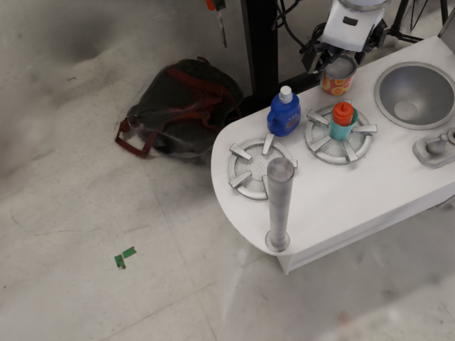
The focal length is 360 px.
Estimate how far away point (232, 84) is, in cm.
109.2
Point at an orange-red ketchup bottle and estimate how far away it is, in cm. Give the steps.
Pixel: (342, 111)
Edge pixels: (333, 111), (352, 115)
Span in pixels = sqrt((352 - 333)^2 + (115 - 111)^2) = 19 px
Real span: about 3.4 cm
Depth = focal length * real span / span in pixels = 360 * 3.4 / 19 = 64.4 cm
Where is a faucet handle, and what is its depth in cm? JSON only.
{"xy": [432, 147], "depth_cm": 65.1}
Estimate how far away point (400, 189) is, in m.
0.663
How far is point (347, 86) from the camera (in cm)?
73.3
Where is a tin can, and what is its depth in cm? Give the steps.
Pixel: (335, 88)
Edge pixels: (320, 81), (350, 85)
Span in pixels = sqrt((350 - 320)^2 + (85 - 81)^2) = 30 px
Real span: about 6.1 cm
Depth = focal length * real span / span in pixels = 360 * 6.1 / 30 = 73.2 cm
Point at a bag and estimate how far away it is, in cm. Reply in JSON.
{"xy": [168, 116], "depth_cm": 109.7}
